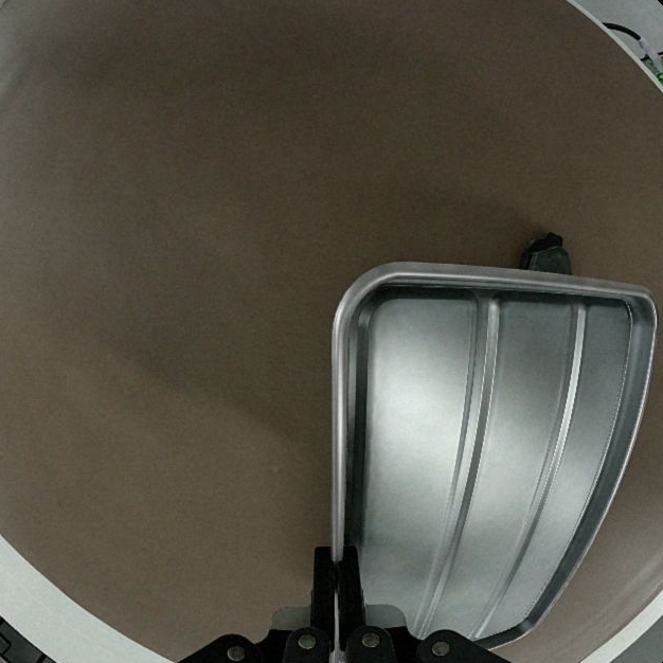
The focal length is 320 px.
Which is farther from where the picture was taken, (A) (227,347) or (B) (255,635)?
(B) (255,635)

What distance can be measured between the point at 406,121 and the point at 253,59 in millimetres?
96

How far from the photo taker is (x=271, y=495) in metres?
0.171

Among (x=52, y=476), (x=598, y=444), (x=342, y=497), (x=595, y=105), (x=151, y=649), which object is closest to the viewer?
(x=342, y=497)

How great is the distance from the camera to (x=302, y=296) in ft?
0.513

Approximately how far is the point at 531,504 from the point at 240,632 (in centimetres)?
27.0

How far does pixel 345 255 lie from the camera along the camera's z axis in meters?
0.153

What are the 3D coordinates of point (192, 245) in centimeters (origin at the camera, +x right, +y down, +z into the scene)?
(-7.2, -4.5, 15.3)

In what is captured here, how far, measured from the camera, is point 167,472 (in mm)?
168

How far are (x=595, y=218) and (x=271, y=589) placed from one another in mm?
336

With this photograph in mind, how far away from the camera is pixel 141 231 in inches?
5.98

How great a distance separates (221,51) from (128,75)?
0.069 metres

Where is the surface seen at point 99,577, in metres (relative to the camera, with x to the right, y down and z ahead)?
(-0.222, 0.236, 0.187)

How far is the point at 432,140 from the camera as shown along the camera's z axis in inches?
5.66

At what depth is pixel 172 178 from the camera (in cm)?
14.8

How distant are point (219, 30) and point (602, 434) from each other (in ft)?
1.020

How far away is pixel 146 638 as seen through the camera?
0.198 m

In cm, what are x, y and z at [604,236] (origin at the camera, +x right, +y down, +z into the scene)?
(17.4, -6.1, 14.9)

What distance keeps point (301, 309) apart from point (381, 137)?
0.099m

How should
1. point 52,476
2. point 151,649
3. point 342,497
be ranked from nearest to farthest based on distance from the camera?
point 342,497, point 52,476, point 151,649

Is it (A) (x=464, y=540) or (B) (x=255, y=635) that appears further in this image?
(B) (x=255, y=635)

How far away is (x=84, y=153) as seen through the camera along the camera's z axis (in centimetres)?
14.3

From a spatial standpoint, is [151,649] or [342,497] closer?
[342,497]
